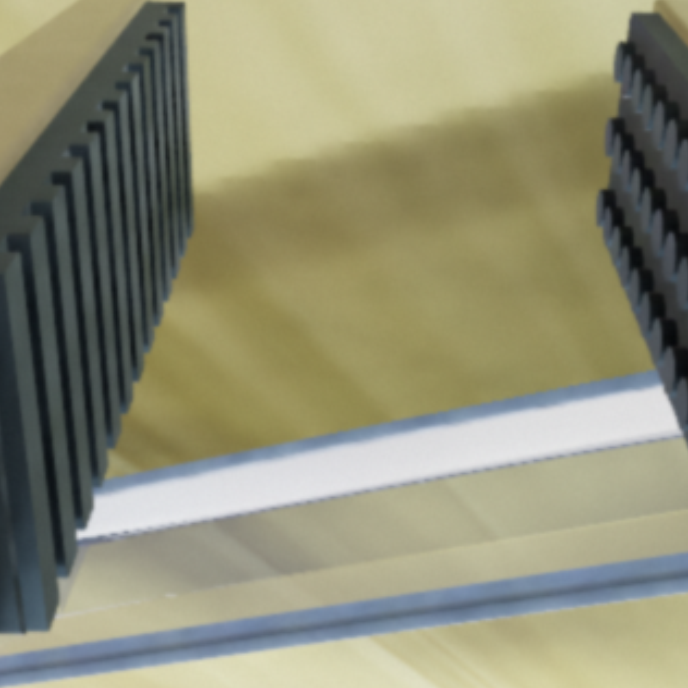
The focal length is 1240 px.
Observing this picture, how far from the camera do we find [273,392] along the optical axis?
0.814 feet

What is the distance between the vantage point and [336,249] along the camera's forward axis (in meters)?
0.21

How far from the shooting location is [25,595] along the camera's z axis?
0.06m

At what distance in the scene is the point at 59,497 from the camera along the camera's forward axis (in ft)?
0.20

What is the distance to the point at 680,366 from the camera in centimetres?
7.6

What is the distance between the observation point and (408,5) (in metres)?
0.16

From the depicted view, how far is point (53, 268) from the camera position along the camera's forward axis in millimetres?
60

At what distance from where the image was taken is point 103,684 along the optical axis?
1.367 ft

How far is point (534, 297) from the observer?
0.22 metres
